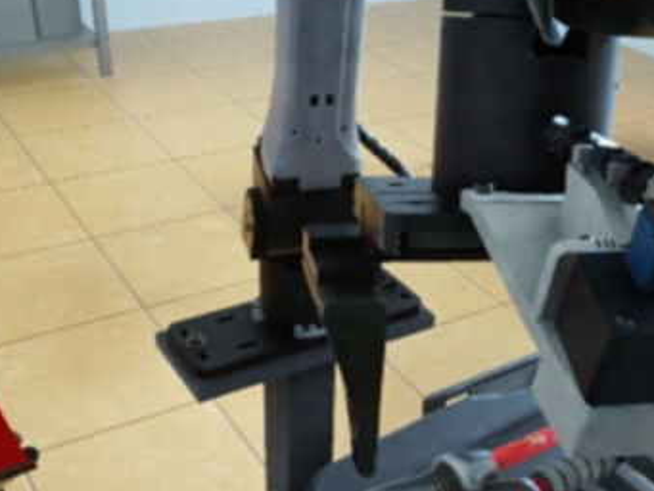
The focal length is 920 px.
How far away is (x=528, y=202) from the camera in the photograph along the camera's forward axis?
10.53 inches

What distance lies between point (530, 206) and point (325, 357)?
460mm

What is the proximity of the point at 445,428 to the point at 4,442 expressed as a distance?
1.225 feet

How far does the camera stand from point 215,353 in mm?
685

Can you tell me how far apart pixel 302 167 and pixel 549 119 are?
0.352m

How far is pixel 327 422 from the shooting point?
775 mm

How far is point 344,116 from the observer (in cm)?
59.7

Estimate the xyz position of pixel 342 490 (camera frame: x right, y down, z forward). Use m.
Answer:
(0.012, 0.183, 0.676)

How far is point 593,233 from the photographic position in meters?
0.236

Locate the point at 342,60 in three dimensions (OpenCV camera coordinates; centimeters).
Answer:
(1.0, -11.1, 57.0)

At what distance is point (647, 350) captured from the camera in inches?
7.87

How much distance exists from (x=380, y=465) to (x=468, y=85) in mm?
474

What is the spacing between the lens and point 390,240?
272 mm

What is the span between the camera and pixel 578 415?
21.6 cm

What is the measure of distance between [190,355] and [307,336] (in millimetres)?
89

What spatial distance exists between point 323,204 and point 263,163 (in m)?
0.050

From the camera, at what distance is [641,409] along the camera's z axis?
0.701ft

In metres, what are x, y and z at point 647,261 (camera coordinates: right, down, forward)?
(0.072, 0.004, 0.203)
